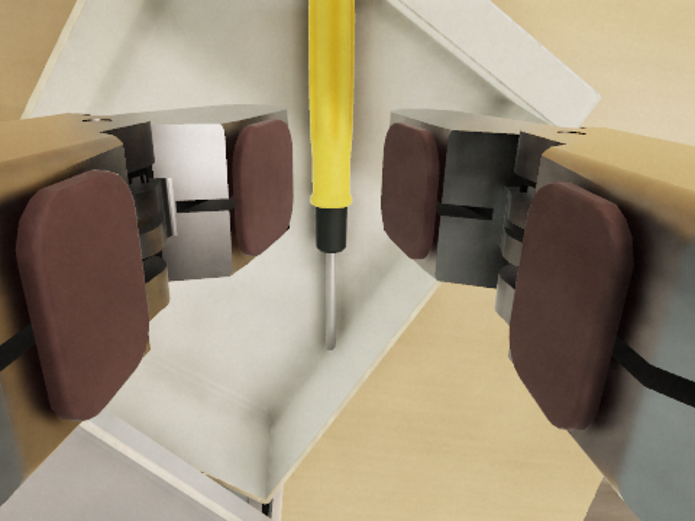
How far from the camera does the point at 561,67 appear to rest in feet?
0.610

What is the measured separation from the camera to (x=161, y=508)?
22.9 cm

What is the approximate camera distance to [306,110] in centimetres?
23.8

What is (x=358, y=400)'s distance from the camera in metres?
0.313

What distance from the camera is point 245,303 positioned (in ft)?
0.885

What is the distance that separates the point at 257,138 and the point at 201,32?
0.142m

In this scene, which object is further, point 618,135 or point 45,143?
point 618,135

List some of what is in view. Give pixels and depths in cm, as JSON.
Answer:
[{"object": "yellow handled screwdriver", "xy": [329, 226], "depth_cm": 24.1}]

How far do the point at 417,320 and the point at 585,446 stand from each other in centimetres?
23.3

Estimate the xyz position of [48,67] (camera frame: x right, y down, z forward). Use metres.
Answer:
(-0.101, -0.065, 0.172)

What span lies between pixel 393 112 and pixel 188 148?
57mm

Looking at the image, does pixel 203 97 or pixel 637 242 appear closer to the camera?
pixel 637 242

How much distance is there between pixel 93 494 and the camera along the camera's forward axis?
0.224 m

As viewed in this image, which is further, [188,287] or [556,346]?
[188,287]

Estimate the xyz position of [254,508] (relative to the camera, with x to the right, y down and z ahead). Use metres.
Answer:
(-0.044, 0.117, 0.240)

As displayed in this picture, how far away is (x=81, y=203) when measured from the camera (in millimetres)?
59

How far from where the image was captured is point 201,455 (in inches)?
9.61

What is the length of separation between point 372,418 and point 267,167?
0.778ft
